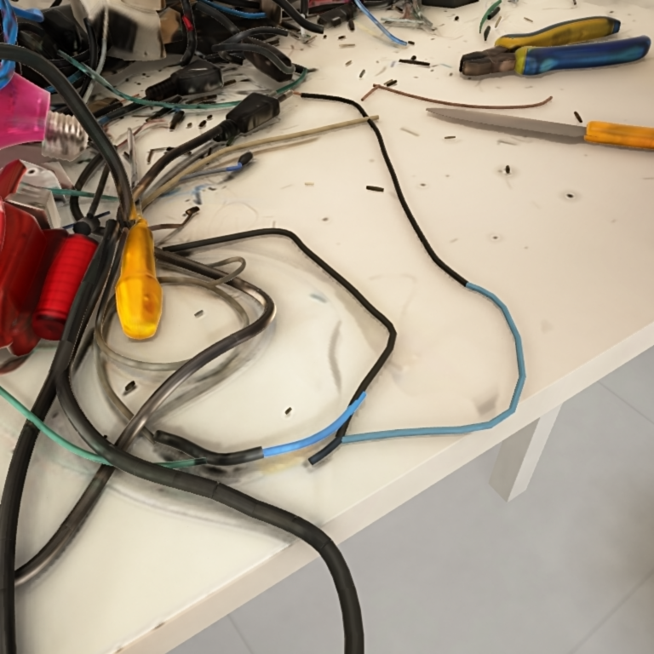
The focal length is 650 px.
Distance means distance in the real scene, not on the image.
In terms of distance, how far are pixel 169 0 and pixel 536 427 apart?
713 mm

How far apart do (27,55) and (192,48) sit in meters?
0.226

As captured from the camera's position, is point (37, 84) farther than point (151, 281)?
Yes

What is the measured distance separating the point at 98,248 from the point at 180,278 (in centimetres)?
4.1

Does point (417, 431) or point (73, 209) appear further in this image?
point (73, 209)

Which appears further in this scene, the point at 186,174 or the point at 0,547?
the point at 186,174

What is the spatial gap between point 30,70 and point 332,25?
238 mm

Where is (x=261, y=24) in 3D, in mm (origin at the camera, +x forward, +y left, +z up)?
(505, 51, 237)

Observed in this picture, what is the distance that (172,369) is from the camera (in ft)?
0.897

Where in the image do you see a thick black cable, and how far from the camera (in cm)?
(83, 111), 27.9 cm

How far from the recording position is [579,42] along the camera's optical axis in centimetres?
50.6

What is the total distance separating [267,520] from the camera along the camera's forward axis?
23.1 cm

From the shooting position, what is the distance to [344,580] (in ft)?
0.713

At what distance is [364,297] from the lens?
1.015ft

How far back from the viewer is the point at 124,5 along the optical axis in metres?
0.434

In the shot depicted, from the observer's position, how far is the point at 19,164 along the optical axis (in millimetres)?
332

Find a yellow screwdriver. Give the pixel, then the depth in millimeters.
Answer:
(140, 306), 295 millimeters

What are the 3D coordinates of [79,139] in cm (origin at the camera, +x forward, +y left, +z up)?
(38.8, 14.9, 11.3)

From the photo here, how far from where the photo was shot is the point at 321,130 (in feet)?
1.368
